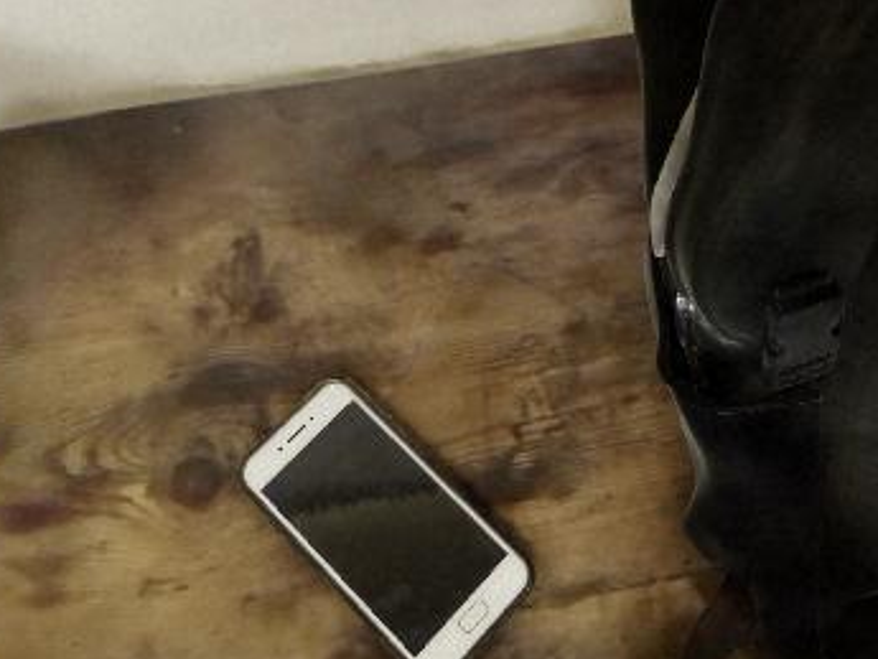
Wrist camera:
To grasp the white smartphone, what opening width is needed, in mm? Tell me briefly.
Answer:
71 millimetres
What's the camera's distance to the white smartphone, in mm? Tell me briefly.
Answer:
Depth: 451 millimetres.
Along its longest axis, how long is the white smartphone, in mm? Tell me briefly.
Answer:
Somewhere around 141 millimetres.
